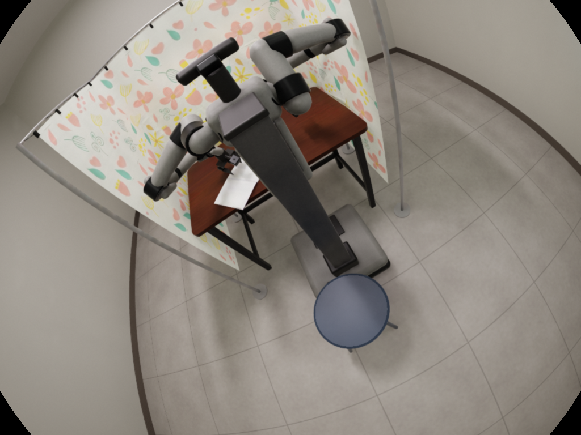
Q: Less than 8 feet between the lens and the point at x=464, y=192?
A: Yes.
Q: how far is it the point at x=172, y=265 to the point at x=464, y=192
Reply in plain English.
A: A string stretched from the point at x=172, y=265 to the point at x=464, y=192 would measure 8.7 feet.
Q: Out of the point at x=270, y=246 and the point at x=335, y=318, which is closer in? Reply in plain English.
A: Of the point at x=270, y=246 and the point at x=335, y=318, nearest the camera position is the point at x=335, y=318.
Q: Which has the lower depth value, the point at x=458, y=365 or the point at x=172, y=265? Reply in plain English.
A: Measured from the camera, the closer of the point at x=458, y=365 and the point at x=172, y=265 is the point at x=458, y=365.
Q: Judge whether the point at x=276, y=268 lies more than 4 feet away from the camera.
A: Yes.
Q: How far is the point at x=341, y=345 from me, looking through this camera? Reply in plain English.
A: The range from the camera to the point at x=341, y=345 is 2.8 feet.
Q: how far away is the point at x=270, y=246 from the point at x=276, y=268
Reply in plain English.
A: The distance separating the point at x=276, y=268 and the point at x=270, y=246 is roughly 0.6 feet.
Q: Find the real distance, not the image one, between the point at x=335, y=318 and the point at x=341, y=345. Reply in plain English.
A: distance from the point at x=335, y=318 to the point at x=341, y=345 is roughly 0.4 feet
